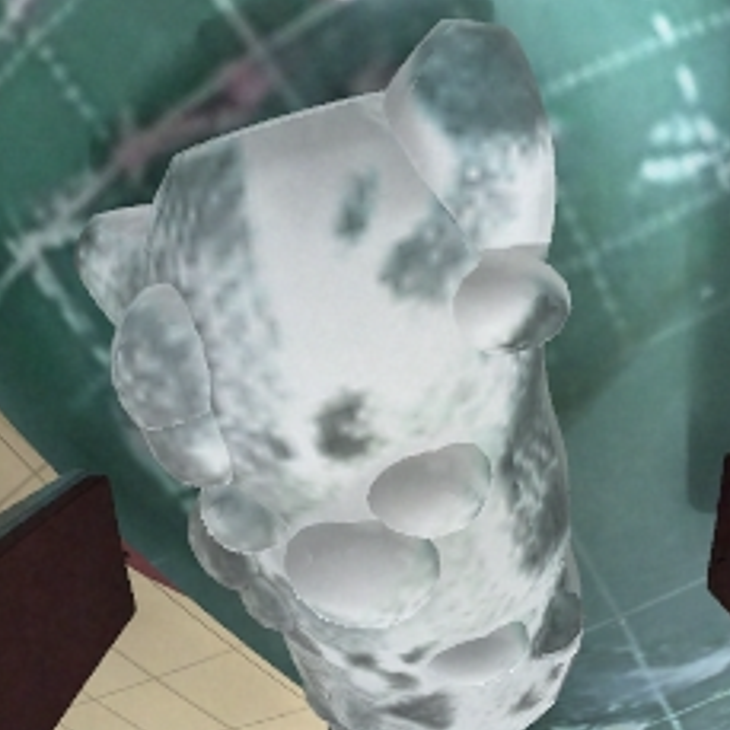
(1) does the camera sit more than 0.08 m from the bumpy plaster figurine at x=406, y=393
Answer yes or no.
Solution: no
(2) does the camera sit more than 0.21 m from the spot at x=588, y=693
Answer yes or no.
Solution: no
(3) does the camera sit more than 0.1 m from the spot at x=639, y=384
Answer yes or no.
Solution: no
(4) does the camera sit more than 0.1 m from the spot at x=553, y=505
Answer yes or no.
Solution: no
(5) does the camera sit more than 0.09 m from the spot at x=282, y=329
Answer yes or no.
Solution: no
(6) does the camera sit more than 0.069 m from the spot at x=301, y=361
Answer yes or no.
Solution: no
